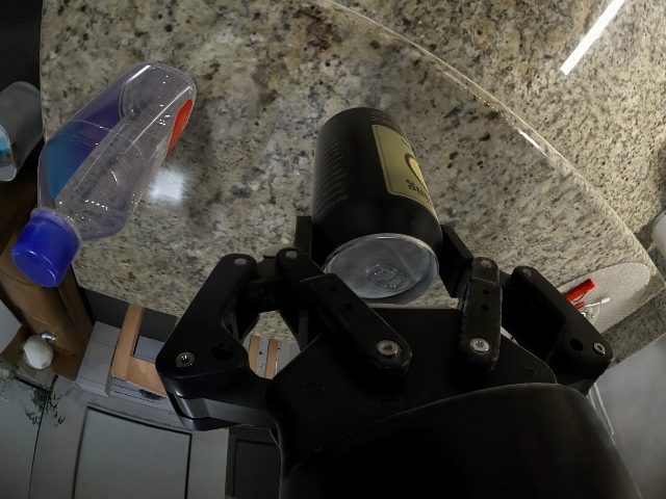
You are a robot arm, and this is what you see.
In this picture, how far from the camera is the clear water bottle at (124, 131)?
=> Looking through the camera, the clear water bottle at (124, 131) is about 13.9 centimeters away.
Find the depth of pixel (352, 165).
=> Seen from the camera, pixel (352, 165) lies at a depth of 15.2 centimeters.
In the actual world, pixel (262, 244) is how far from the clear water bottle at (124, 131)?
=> Measured in 3D, the distance from pixel (262, 244) to the clear water bottle at (124, 131) is 23.5 centimeters.
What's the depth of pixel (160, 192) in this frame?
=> Looking through the camera, pixel (160, 192) is about 30.0 centimeters away.
